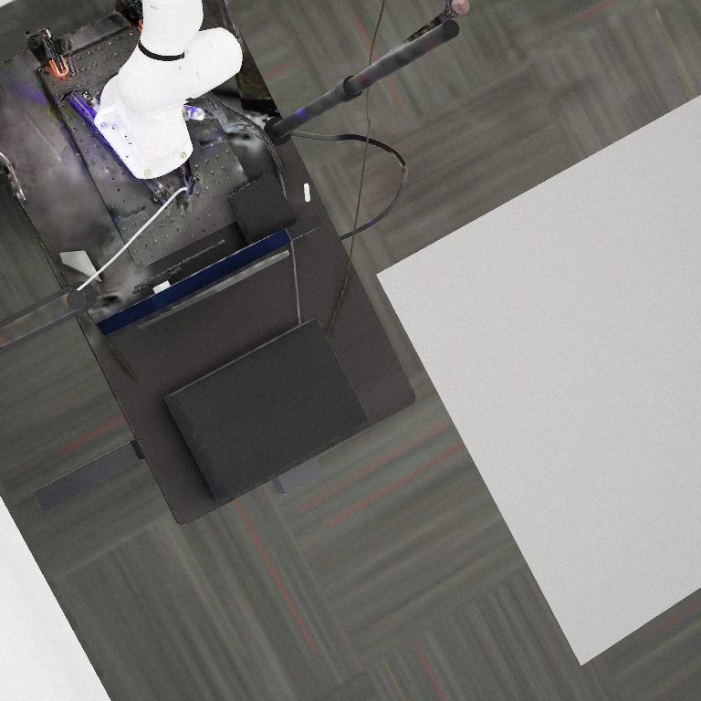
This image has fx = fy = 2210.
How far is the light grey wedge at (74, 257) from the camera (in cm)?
455.0
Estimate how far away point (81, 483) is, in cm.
548.3
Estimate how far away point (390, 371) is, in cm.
474.1
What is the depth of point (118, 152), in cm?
452.0
